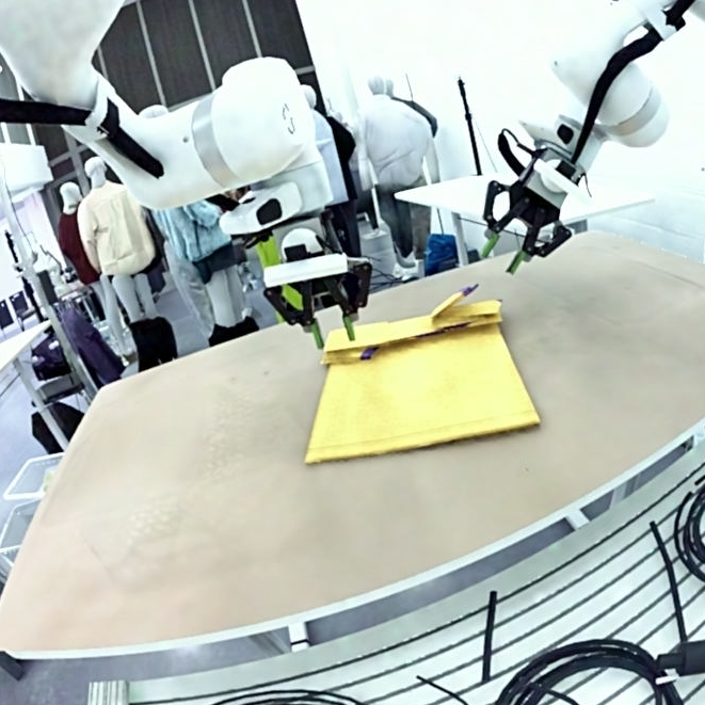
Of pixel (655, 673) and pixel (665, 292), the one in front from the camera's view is pixel (655, 673).
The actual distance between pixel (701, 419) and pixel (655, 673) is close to 250 millimetres.
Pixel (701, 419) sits 321 millimetres from the camera.
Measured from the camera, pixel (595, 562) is 363 millimetres away.
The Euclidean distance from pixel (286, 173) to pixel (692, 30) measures 1871 millimetres.
